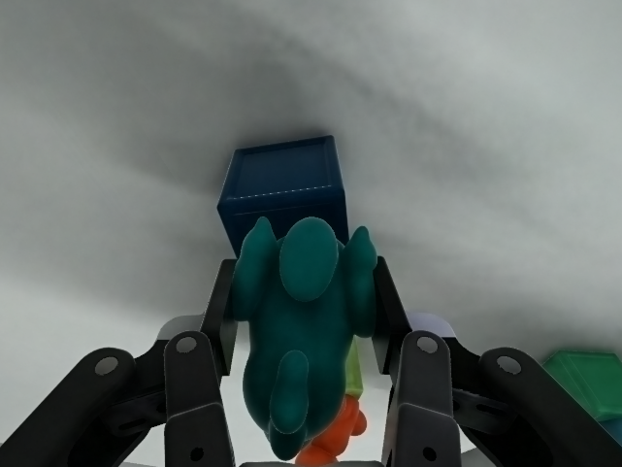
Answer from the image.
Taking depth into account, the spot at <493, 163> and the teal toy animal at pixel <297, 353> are 16cm apart.
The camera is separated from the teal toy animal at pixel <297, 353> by 9cm.
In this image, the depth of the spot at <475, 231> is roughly 22cm.
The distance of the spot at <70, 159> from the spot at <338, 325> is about 17cm.
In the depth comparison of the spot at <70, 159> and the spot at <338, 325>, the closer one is the spot at <338, 325>.
